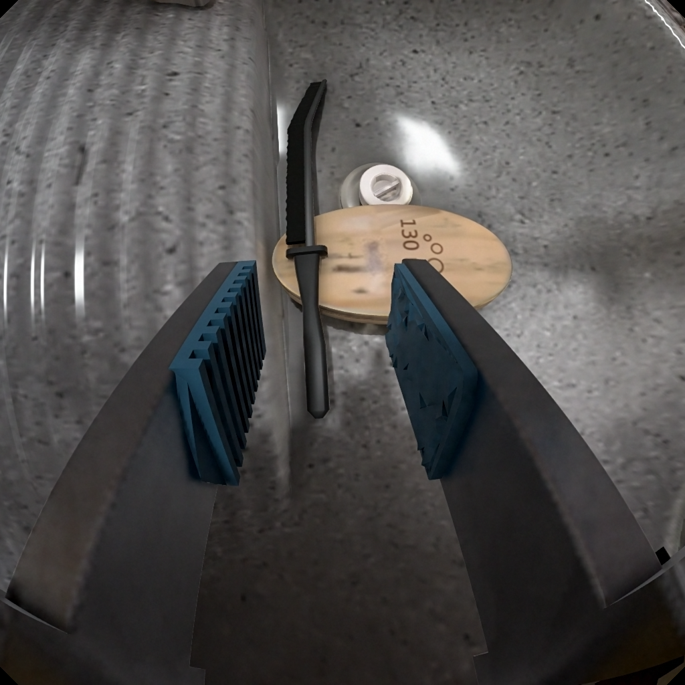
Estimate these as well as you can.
Compared with the fingertips, point (x=43, y=359) sits off to the side by 113 millimetres left.
When point (x=5, y=296) and point (x=491, y=207) are compared by distance to the fingertips, the closer is point (x=5, y=296).
The gripper's remaining advance to be level with point (x=43, y=359) is 11 millimetres.
